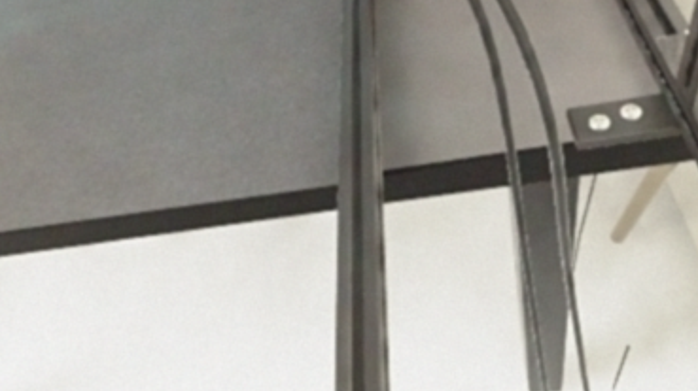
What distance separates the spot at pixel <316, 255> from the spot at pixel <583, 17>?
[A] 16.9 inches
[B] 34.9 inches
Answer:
[B]
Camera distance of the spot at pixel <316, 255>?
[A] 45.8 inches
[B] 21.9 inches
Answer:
[A]
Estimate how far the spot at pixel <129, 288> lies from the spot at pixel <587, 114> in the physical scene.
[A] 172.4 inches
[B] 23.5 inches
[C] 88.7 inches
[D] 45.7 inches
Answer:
[D]
